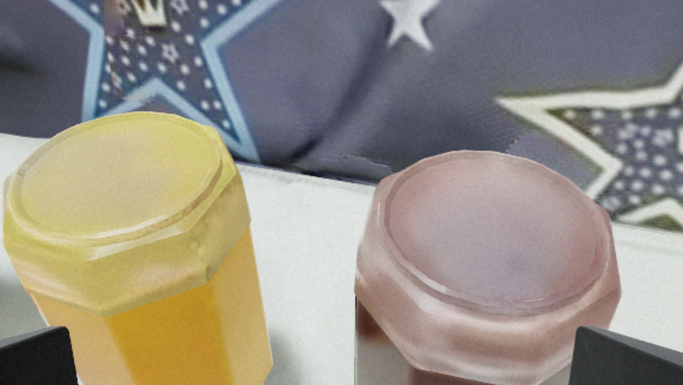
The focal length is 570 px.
Give me the depth of pixel 410,29. -> 266 millimetres
Does the gap between the lens and pixel 74,48 exceed 200 millimetres? Yes or no? -> Yes
What's the length of the vector from pixel 460,182 to pixel 360,346? -> 59 millimetres
Give me the range from the camera to pixel 521,150. -> 297 millimetres
distance pixel 222,175 and pixel 521,150 -> 182 millimetres
what is distance between pixel 74,48 and pixel 410,29 -> 197 millimetres
Find the distance between pixel 360,346 and the camera. -> 175 millimetres
